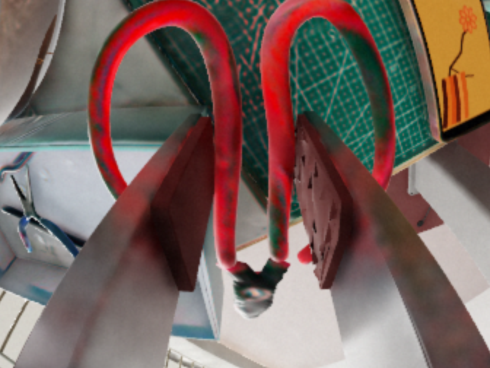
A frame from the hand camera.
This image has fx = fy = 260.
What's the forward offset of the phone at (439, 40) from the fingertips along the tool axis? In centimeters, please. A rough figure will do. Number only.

8

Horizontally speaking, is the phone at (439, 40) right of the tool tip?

Yes

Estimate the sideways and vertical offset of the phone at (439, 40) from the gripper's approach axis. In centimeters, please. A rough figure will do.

right 12 / up 5

